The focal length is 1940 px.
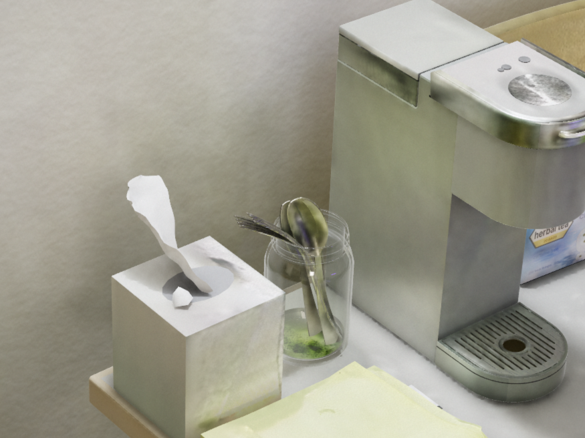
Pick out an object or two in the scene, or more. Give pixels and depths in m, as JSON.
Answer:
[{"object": "tissue", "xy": [143, 196], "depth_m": 1.736}, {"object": "spoon", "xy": [311, 215], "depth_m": 1.778}, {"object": "gray coffee maker", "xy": [422, 209], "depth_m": 1.776}]

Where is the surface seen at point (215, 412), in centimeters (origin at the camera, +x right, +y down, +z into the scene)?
(-6.9, 17.3, 172.7)

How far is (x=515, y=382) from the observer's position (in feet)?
5.851

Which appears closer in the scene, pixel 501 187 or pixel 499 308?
pixel 501 187

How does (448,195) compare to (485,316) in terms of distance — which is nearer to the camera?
(448,195)

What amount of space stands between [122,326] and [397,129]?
1.007 feet

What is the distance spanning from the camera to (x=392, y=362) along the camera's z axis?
1.844 m

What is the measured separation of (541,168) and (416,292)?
227 mm

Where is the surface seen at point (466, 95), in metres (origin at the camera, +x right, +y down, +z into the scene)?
(0.150, -0.106, 1.669)

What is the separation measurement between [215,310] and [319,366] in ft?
0.607

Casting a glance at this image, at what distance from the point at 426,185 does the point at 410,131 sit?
52 mm

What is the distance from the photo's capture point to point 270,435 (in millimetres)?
1700

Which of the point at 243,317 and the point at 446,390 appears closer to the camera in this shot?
the point at 243,317

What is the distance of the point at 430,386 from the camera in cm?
181.6

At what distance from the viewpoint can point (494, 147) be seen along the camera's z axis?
5.469 ft

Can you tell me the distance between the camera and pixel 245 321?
5.560 ft

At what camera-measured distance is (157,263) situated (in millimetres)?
1744

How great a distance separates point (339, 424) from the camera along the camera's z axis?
1719 millimetres
